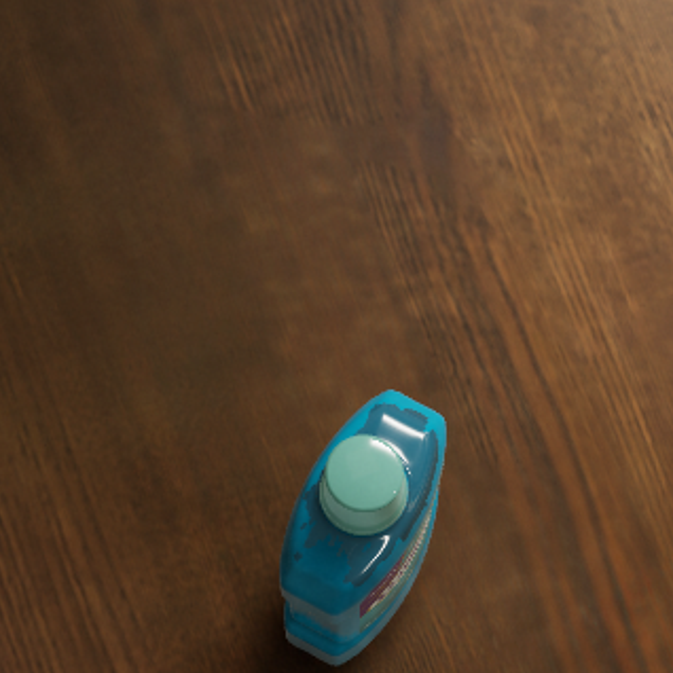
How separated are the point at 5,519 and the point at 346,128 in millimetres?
190

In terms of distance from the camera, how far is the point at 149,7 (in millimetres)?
1209

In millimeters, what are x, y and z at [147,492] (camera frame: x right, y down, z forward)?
(-68, 56, 1164)

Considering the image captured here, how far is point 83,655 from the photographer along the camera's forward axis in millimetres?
1150

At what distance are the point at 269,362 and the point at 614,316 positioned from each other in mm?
127

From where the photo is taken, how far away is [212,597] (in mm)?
1155

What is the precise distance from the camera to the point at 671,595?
1.16 meters

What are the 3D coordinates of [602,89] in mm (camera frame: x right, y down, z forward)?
(99, -92, 1201)

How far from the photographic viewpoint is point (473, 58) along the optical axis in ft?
3.95

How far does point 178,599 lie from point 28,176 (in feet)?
0.55

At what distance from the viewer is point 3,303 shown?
1.18 meters

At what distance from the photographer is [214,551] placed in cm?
115.9

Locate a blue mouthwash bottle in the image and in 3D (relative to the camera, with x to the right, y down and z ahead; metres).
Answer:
(367, 568), at (0.010, 0.073, 1.022)

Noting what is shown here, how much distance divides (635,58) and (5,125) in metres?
0.23

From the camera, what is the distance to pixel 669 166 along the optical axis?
119.4cm
